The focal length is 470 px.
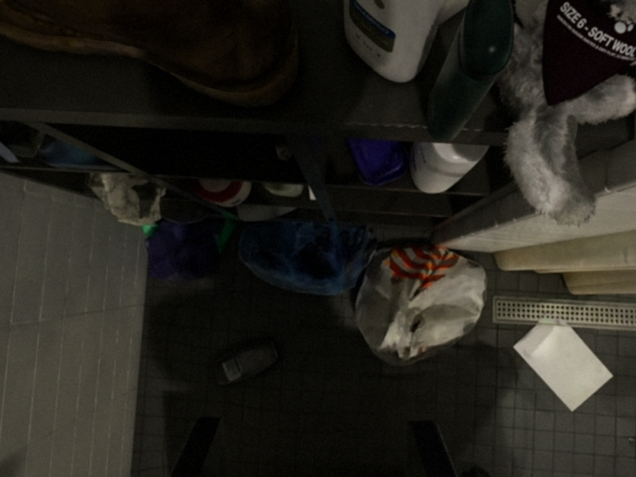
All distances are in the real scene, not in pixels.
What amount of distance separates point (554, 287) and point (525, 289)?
0.08 m

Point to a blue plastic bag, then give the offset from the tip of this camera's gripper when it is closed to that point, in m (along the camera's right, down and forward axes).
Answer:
[261,250], offset (-0.130, -0.029, 0.959)

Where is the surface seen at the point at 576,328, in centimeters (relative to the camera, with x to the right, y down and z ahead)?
(67.9, 23.7, 121.9)

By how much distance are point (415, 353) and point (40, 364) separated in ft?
2.51

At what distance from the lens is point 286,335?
4.183 ft

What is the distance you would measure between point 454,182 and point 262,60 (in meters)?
0.34

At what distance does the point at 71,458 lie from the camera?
100.4 centimetres

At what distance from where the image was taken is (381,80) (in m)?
0.37

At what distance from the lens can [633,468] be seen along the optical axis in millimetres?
1184

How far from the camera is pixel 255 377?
4.176 feet

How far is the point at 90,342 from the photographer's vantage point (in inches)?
41.41

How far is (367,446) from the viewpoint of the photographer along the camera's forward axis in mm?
1237

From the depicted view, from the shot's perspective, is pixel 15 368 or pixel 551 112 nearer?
pixel 551 112

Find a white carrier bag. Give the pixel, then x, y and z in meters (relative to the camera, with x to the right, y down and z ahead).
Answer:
[415, 311], at (0.226, 0.169, 1.087)

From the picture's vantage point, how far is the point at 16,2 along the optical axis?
0.24 metres

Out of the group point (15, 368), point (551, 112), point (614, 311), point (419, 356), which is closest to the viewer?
point (551, 112)

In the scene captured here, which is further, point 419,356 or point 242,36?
point 419,356

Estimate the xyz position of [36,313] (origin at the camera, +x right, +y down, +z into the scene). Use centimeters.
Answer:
(-51.9, 13.8, 87.0)

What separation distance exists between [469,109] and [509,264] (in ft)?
2.99
